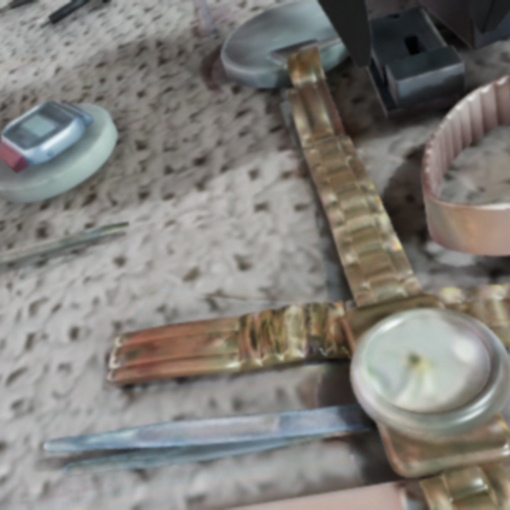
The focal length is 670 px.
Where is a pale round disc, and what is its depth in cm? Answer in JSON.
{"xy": [57, 173], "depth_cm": 25.3}
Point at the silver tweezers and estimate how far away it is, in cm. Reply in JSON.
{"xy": [152, 437], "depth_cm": 15.2}
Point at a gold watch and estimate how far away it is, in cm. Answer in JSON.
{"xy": [435, 393], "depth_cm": 13.4}
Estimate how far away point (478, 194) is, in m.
0.185
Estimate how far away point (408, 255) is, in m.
0.178
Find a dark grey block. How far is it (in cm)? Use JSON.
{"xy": [417, 70], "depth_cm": 21.1}
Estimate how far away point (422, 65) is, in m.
0.211
